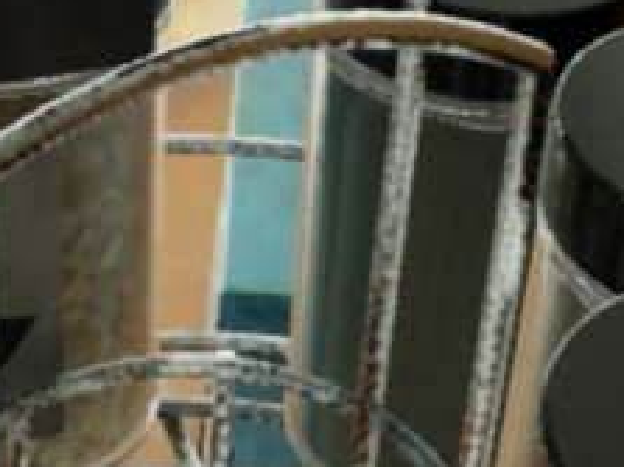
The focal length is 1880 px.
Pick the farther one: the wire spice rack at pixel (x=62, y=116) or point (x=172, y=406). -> Point (x=172, y=406)
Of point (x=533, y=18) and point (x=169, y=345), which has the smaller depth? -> Point (x=533, y=18)
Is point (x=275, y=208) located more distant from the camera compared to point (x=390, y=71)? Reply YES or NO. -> YES
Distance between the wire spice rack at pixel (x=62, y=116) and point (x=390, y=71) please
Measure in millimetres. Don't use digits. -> Seventy-six millimetres
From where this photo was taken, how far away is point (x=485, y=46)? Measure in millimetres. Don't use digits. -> One hundred seventy-three millimetres
